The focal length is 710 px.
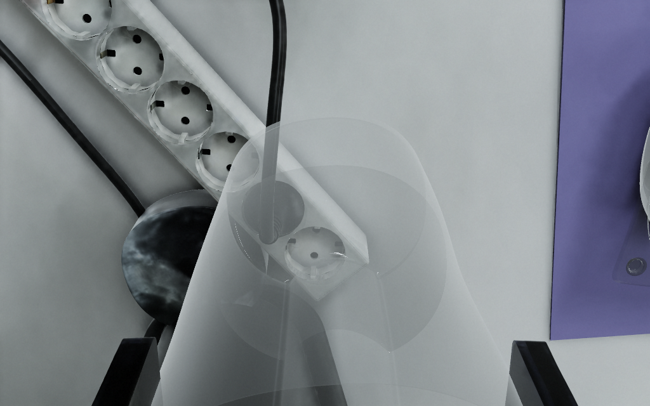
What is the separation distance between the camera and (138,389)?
0.480ft

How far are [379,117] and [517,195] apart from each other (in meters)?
0.111

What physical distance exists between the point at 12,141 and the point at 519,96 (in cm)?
33.4

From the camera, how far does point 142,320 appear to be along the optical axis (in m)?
0.522

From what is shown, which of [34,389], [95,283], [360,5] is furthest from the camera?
[34,389]

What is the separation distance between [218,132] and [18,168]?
15.2 cm

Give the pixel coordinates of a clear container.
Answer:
(280,258)

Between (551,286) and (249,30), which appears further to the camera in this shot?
(551,286)

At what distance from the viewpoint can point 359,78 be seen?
0.456 metres

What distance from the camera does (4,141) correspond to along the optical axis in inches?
18.53

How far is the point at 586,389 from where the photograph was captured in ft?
1.792

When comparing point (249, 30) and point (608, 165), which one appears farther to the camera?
point (608, 165)

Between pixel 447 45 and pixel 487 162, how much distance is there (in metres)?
0.084

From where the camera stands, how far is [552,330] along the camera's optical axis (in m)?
0.524

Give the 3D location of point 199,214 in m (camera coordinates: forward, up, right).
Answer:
(0.456, -0.007, -0.080)

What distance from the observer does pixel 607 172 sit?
1.568 ft

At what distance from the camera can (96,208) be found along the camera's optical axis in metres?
0.489

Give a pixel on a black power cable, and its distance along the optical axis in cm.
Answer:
(35, 86), 45.0 cm

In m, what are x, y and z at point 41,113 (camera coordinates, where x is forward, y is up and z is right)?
(0.464, 0.059, -0.185)
